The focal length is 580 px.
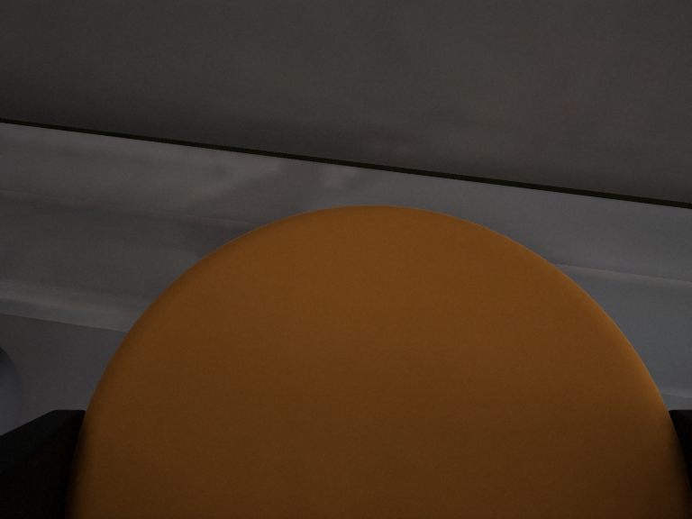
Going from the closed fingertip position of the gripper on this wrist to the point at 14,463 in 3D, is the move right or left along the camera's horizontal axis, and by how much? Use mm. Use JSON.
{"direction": "left", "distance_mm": 35}

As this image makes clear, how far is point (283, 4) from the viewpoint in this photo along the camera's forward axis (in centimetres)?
10.6

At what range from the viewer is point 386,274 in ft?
0.258

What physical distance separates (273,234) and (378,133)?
0.061 metres

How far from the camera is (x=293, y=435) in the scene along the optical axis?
6.8 centimetres

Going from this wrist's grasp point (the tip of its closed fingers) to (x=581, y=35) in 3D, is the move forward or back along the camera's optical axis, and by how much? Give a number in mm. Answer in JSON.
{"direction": "forward", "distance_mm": 27}

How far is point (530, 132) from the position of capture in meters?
0.126

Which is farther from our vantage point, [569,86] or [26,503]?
[569,86]

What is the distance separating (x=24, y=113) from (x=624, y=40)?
13.8 cm

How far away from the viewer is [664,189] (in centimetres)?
13.7

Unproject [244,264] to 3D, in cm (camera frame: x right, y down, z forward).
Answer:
(-1.4, 0.1, 8.0)

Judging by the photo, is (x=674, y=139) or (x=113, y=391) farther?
(x=674, y=139)

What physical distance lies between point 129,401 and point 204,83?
8.1cm

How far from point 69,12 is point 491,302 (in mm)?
100

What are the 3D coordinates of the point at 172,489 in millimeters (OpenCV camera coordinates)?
(-19, 26, 65)

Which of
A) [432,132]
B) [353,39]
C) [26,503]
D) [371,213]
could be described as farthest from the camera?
[432,132]

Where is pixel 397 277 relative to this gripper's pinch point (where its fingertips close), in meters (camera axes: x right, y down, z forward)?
(0.005, -0.022, 0.003)

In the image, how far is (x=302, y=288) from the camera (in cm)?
7.8

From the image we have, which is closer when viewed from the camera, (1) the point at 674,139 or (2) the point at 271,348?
(2) the point at 271,348

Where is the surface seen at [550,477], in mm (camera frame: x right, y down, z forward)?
(23, 24, 65)

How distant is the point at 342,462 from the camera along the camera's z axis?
6.6cm

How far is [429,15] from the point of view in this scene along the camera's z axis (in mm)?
104

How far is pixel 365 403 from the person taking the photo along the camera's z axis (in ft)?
0.229

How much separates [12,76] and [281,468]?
119 millimetres

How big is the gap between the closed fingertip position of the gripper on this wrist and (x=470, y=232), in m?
0.033

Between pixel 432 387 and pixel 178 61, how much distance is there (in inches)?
3.56

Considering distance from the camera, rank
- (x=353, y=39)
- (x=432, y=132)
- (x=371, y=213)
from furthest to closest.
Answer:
(x=432, y=132), (x=353, y=39), (x=371, y=213)
